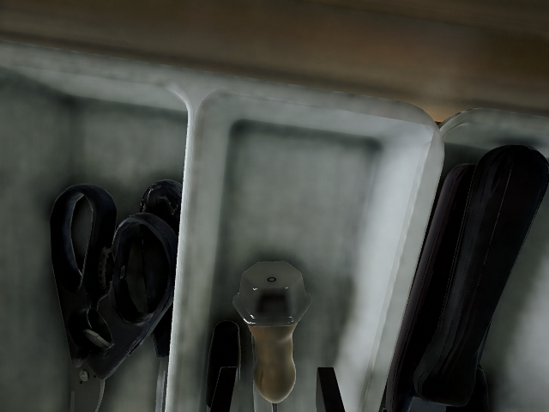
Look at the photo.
In the gripper frame, the vertical correction needed to align with the spot at pixel <331, 148> is 10.3 centimeters up.
I can touch the black-handled utensils at pixel <463, 318> with my fingertips by moving 9.4 centimeters right, 2.0 centimeters up and 1.7 centimeters forward.
In the gripper's frame, the spot at pixel <277, 396> sits relative to its pointing line, up or down, at 3.2 centimeters down.
The in-plane displacement between the gripper axis and the spot at pixel <503, 314> amounts to 13.7 centimeters right and 0.5 centimeters up.
